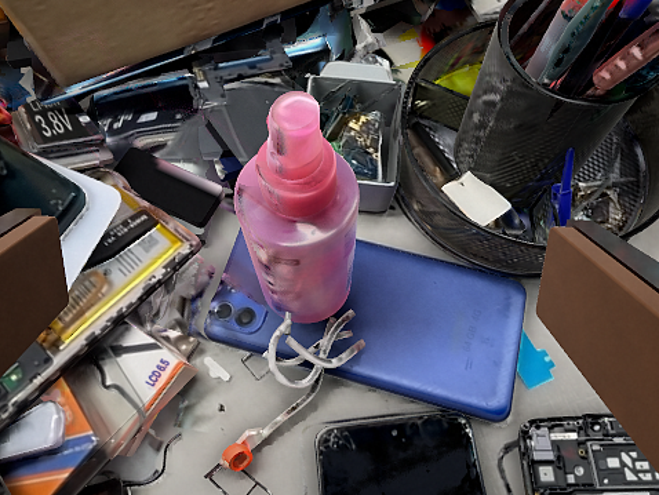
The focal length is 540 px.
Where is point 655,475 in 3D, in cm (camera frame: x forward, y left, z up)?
(26.1, -15.2, -10.6)

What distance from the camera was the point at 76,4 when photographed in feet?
0.80

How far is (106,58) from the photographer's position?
27.5cm

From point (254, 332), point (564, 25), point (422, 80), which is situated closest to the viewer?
point (564, 25)

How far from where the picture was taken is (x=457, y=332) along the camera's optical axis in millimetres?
283

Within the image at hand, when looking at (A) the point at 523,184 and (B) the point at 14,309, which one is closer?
(B) the point at 14,309

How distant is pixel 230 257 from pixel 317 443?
10.8 centimetres

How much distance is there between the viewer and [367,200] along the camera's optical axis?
30.3 cm

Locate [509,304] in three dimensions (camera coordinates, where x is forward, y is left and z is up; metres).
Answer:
(0.289, -0.094, -0.029)

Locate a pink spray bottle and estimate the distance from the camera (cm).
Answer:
(301, 248), 19.8 cm

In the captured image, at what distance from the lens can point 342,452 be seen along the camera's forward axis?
260 millimetres

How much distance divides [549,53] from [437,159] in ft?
0.35

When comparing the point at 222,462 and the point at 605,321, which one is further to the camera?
the point at 222,462

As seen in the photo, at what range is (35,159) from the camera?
269 mm

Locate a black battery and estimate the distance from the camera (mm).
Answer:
(58, 117), 291 mm

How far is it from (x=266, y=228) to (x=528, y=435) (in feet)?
0.55

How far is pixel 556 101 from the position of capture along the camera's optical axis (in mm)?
231

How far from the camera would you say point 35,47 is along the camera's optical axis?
252mm

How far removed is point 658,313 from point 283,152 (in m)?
0.12
